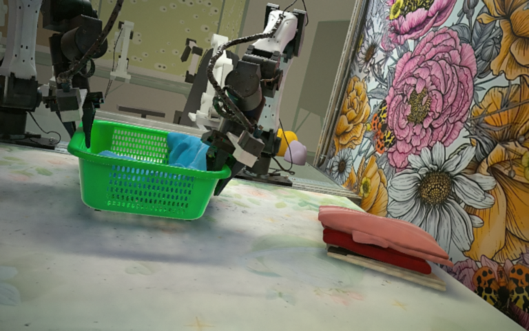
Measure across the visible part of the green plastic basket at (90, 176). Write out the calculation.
Actual size ≈ 22.1 cm
Edges: (78, 163), (218, 180)
Size in the image = √((218 - 78)² + (180 - 163)²) = 141 px
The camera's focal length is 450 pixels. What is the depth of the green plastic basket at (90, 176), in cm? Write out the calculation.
Distance from the camera = focal length × actual size / size in the image = 450 × 22.1 / 141 = 70.5 cm
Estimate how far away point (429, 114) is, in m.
1.08
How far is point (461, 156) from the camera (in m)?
0.96
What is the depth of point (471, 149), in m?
0.94
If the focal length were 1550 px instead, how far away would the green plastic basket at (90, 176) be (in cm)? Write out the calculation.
Distance from the camera = focal length × actual size / size in the image = 1550 × 22.1 / 141 = 242.9 cm
